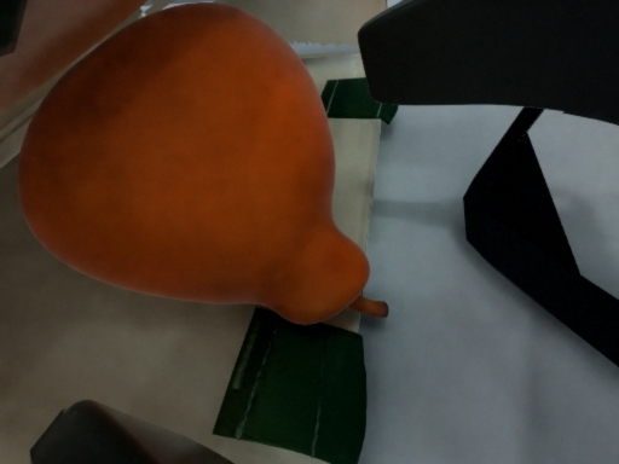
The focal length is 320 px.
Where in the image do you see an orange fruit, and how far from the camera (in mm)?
[226,178], 61 mm

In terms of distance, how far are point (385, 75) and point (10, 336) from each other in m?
0.14

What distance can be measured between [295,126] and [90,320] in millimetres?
96

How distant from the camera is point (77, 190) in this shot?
5.9cm

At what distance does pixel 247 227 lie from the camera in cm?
6.7

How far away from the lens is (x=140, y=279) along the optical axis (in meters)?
0.07

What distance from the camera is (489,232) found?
0.367 ft

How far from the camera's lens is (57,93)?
2.29 inches

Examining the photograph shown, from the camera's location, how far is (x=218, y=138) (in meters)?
0.06

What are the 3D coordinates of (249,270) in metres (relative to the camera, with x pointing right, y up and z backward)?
(-0.014, -0.009, -0.074)

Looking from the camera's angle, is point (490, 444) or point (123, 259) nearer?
point (123, 259)

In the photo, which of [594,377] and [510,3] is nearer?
[510,3]

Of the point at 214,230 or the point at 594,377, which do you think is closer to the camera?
the point at 214,230

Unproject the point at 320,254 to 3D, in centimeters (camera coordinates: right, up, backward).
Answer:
(0.3, -0.6, -8.5)

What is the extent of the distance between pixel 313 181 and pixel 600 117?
7.4 cm

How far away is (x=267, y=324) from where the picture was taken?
103 millimetres

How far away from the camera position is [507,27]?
0.07 metres

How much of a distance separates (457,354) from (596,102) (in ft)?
0.26
